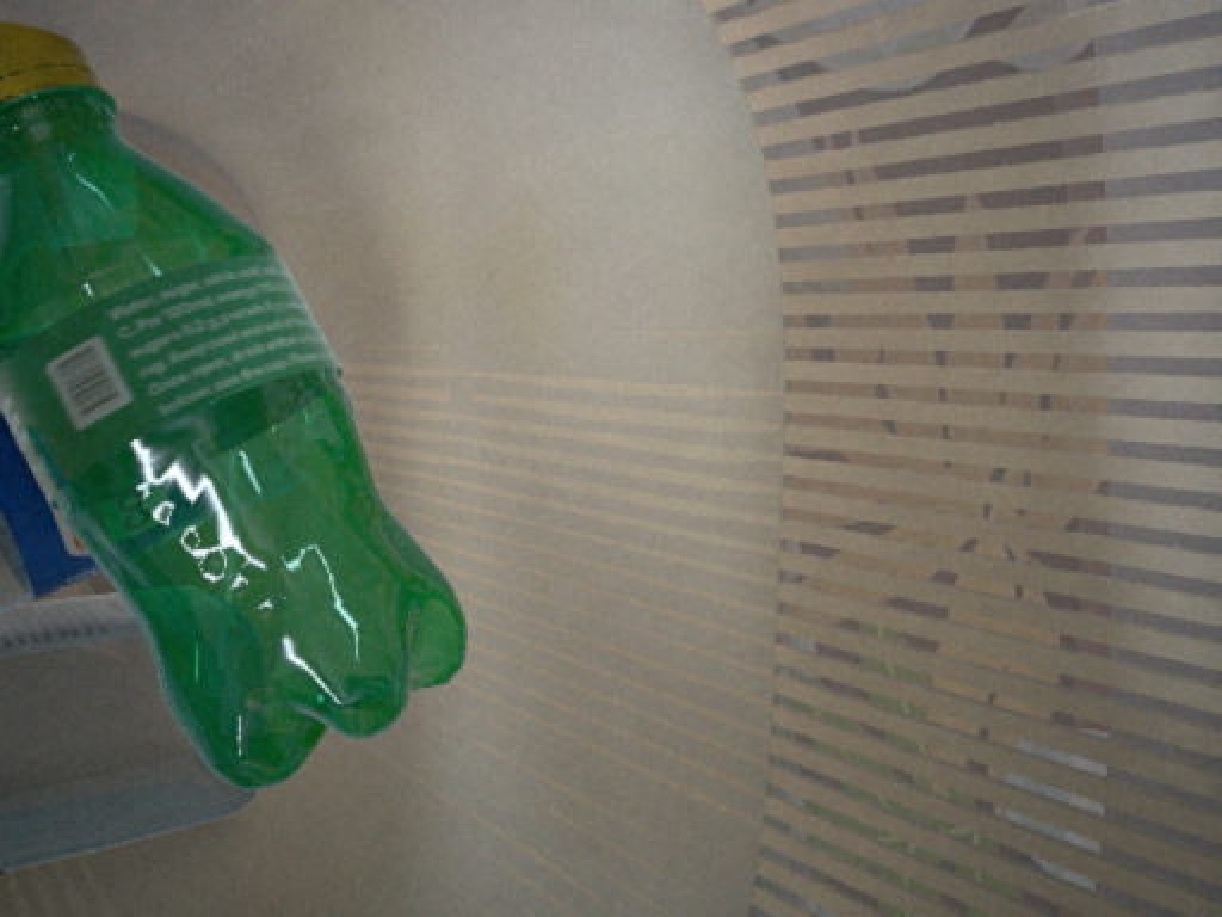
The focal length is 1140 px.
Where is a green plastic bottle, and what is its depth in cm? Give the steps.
Pixel: (232, 557)
Endpoints: (14, 98), (359, 740)
Size in the image = sqrt((359 - 14)**2 + (740 - 98)**2) = 729 px
Physical size ~ 13.9 cm
Distance from the camera = focal length * physical size / size in the image = 1140 * 13.9 / 729 = 21.7 cm
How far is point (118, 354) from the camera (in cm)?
20.1
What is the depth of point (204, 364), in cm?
20.5
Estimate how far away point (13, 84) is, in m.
0.217
